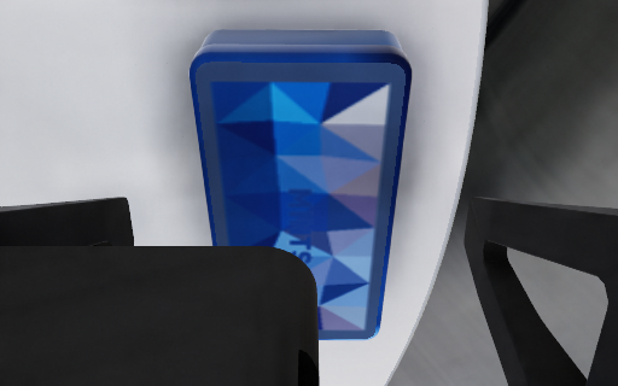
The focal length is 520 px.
What's the distance from my viewpoint to the blue rectangular case at (303, 153)?
=> 4.8 in
What's the distance from my viewpoint to the surface at (383, 346)?
=> 7.6 in
What's the distance from my viewpoint to the surface at (215, 247)?
=> 2.2 in
What's the distance from my viewpoint to the surface at (392, 191)?
=> 5.0 in
What's the distance from my viewpoint to the surface at (569, 34)?
=> 19.5 in
